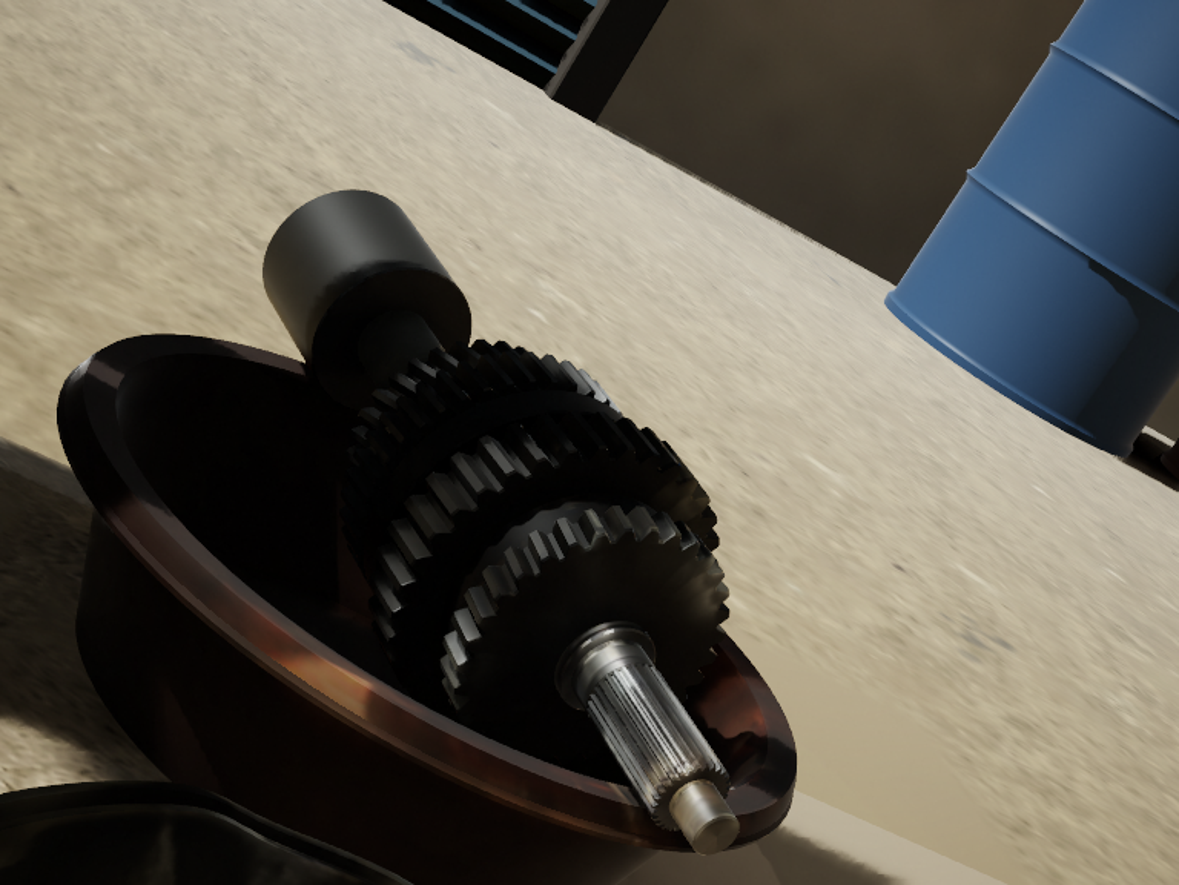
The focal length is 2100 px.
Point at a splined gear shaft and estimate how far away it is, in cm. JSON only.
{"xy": [581, 604], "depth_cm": 97.8}
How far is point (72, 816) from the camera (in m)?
0.64
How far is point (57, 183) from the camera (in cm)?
175.7
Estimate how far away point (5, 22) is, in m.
2.17
